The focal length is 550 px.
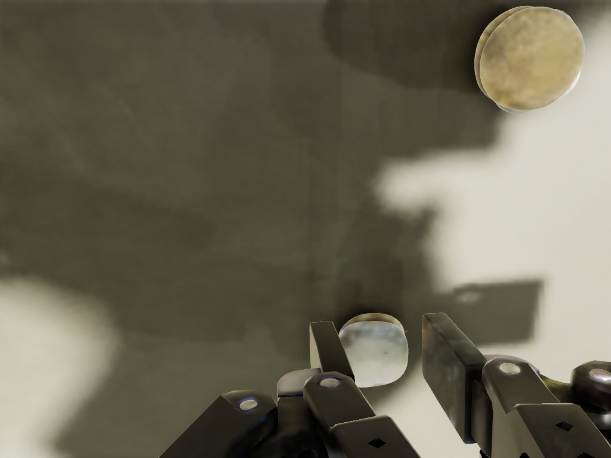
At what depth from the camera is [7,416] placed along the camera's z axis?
7.38 inches

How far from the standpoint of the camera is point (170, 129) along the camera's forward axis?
0.150 m

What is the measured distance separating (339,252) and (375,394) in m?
0.062

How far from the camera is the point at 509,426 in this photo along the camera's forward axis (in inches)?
4.24

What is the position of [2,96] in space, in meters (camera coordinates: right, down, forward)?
(-0.079, -0.034, 0.142)

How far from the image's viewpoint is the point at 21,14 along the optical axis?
134mm

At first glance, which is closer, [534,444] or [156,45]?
[534,444]

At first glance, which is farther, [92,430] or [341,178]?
[92,430]

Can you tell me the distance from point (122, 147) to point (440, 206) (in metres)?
0.095

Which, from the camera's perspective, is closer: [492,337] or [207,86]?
[207,86]

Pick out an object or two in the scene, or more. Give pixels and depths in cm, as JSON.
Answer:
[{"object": "round tan disc", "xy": [520, 67], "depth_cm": 12.7}]

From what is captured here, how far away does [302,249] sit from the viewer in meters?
0.171

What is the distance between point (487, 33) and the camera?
138 mm

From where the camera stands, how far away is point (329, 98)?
0.151 metres

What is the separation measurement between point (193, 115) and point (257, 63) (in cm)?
2.3

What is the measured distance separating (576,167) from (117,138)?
0.137 meters

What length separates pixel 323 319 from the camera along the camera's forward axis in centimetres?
18.4

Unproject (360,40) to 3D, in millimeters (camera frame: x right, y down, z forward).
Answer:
(15, -50, 146)
